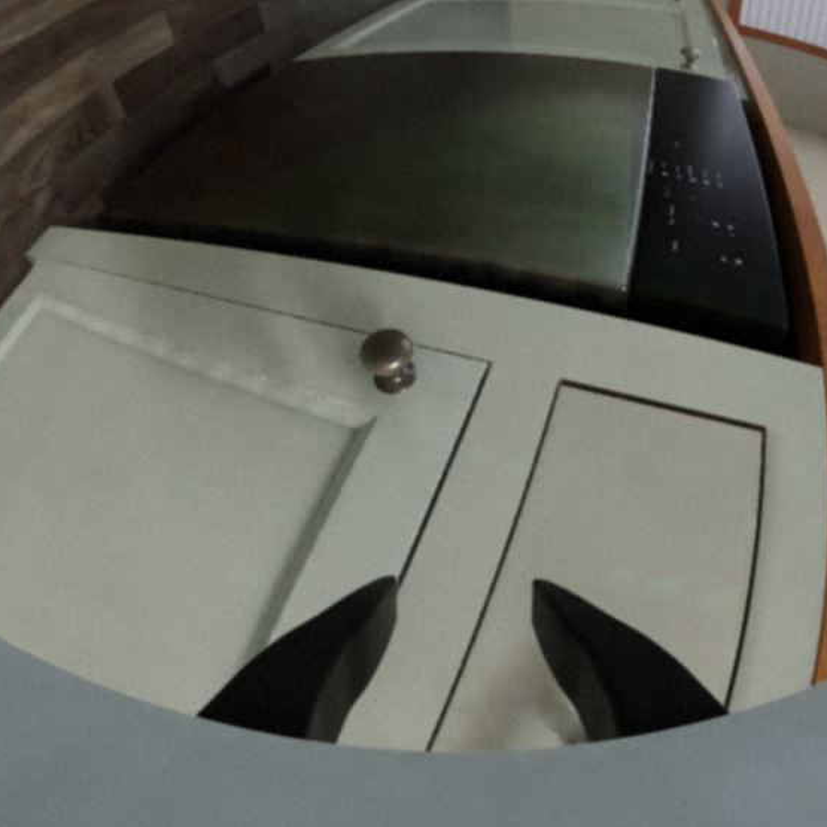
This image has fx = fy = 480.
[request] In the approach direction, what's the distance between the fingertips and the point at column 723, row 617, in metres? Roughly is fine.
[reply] It's 0.04 metres.
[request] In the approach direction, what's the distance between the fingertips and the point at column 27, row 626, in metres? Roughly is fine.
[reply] It's 0.07 metres.
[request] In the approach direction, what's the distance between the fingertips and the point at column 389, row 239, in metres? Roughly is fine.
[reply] It's 0.19 metres.
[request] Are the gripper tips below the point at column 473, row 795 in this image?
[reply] No.
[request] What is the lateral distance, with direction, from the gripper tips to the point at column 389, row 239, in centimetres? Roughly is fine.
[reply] About 5 centimetres to the left, I think.
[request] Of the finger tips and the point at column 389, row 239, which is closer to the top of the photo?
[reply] The point at column 389, row 239 is closer to the top edge than the finger tips.
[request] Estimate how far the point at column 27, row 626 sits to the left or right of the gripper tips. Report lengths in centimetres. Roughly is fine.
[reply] That's 30 centimetres to the left.
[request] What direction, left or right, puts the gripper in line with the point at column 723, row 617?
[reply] Looks like right.
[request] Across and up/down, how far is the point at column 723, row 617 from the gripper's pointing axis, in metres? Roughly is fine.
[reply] It's 0.12 metres to the right and 0.04 metres down.
